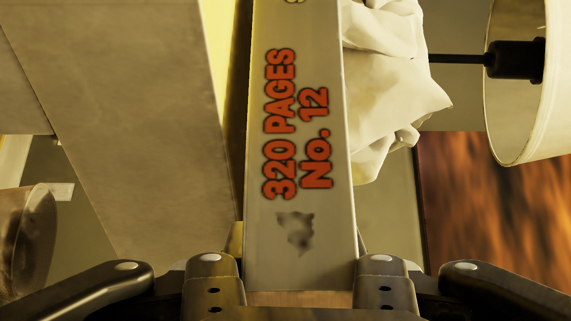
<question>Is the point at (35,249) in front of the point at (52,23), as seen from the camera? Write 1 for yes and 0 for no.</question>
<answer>0</answer>
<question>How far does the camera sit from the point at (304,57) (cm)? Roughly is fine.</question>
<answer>19 cm.</answer>
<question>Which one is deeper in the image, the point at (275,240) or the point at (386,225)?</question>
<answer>The point at (386,225).</answer>
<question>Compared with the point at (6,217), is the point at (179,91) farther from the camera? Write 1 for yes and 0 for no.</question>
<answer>0</answer>
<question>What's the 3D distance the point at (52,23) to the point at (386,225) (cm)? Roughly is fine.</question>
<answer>202 cm.</answer>
